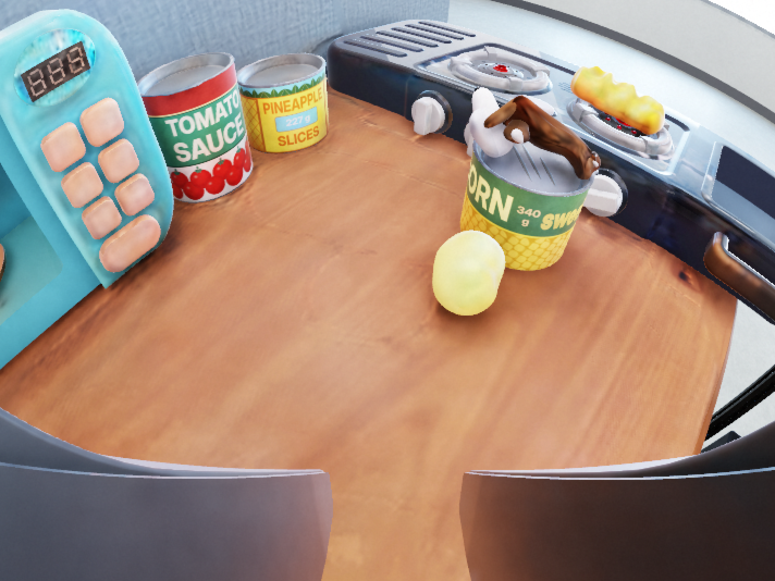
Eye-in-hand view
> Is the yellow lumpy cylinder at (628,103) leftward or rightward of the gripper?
Right
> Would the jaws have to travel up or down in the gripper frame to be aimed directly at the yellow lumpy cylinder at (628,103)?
Up
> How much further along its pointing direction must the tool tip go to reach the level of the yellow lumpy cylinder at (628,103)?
Approx. 221 mm
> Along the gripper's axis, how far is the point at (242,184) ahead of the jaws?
Approx. 218 mm
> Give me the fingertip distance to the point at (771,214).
Approx. 415 mm
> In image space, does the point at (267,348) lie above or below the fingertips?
Above
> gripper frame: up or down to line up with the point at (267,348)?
Down
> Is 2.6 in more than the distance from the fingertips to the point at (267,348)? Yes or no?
No
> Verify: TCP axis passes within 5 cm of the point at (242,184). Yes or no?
No
